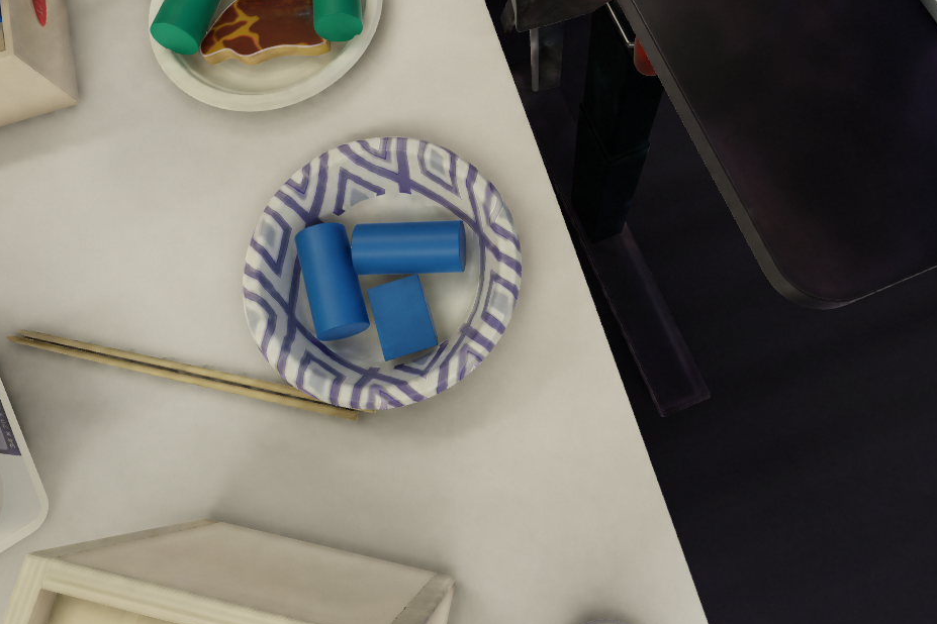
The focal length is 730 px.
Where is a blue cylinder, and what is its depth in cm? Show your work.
Location: (408, 240)
Opposite edges: (350, 249), (465, 245)
Span in pixels = √((465 - 350)² + (249 - 245)²) = 115 px
True span ≈ 6.3 cm
Depth = focal length × true span / span in pixels = 730 × 6.3 / 115 = 40.0 cm
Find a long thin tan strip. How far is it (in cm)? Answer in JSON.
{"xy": [250, 383], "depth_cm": 40.8}
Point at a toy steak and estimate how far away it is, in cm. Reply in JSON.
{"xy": [253, 38], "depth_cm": 46.2}
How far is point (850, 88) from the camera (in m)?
0.286
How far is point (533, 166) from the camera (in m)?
0.443
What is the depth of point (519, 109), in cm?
45.4
